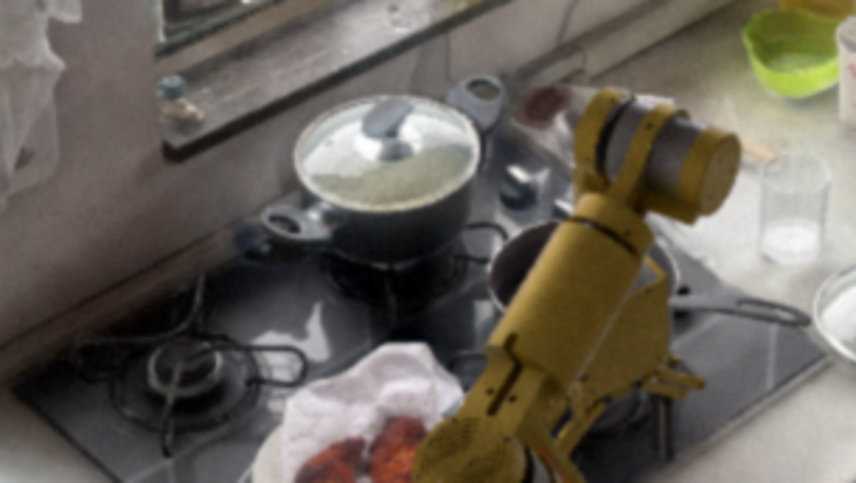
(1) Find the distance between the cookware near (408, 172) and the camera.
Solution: 7.2 feet
